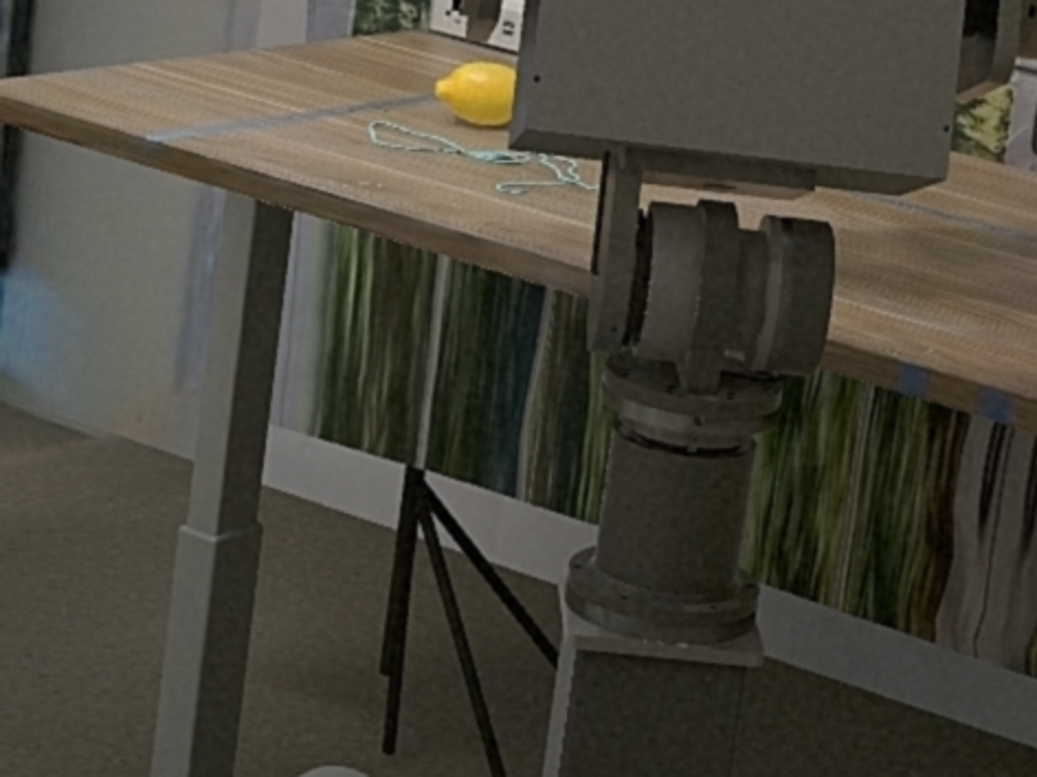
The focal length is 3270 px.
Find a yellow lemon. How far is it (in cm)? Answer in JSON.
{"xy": [491, 91], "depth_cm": 298.3}
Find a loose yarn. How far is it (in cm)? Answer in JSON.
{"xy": [504, 156], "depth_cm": 287.4}
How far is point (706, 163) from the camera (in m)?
2.200
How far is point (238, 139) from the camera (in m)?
2.813
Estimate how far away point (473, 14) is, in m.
2.234
